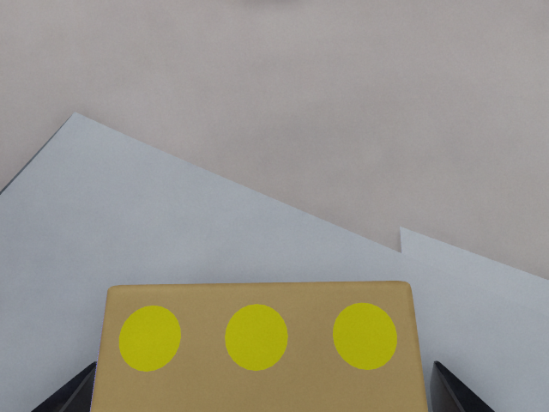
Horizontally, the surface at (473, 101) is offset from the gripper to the right.
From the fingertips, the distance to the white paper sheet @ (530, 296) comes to 9.1cm.
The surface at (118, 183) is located 9.0cm from the end effector's fingertips.
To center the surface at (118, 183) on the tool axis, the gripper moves 5.6cm to the left and 3.4cm up.
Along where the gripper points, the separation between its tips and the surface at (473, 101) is 8.4cm.
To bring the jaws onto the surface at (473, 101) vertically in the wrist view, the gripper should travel 6.1cm up.
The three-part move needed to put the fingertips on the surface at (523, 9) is 11.0cm to the right, 9.5cm up and 11.6cm forward.
